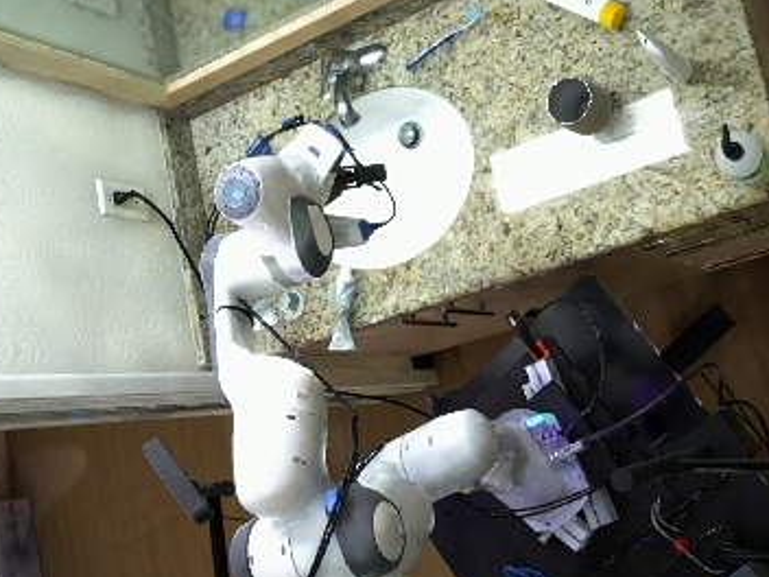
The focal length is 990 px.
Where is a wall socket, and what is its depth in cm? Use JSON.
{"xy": [105, 191], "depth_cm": 189.6}
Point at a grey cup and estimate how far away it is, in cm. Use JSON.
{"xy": [575, 106], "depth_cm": 170.0}
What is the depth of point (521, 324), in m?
1.84
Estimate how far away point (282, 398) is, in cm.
115.3
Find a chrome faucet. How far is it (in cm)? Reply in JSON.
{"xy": [370, 57], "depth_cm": 190.6}
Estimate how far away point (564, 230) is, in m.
1.72
